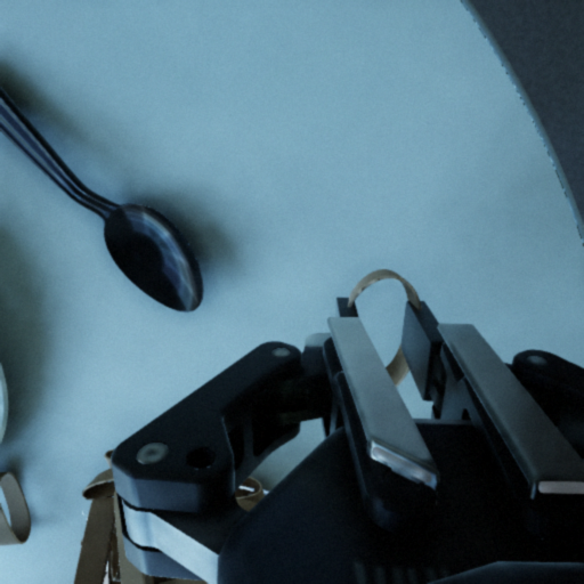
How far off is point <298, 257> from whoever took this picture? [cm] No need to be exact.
20 cm
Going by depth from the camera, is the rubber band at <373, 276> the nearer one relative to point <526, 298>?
yes
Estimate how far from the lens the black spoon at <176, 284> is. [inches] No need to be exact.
8 in
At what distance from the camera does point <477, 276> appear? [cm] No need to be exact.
20 cm
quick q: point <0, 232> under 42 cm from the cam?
yes
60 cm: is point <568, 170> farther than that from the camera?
yes
